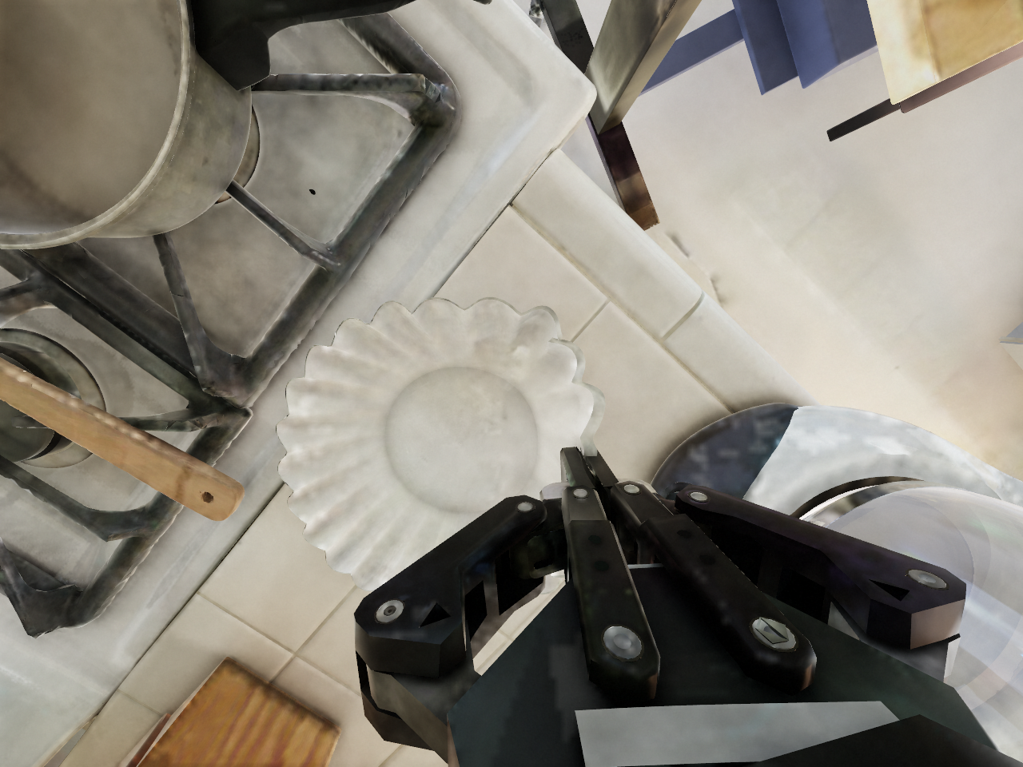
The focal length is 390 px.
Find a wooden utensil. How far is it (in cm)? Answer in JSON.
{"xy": [211, 498], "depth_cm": 23.7}
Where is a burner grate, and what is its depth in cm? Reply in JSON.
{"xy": [186, 338], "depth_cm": 21.8}
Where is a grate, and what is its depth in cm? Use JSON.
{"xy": [33, 595], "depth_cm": 26.5}
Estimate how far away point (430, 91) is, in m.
0.194
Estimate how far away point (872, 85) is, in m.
1.027
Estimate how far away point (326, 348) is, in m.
0.159
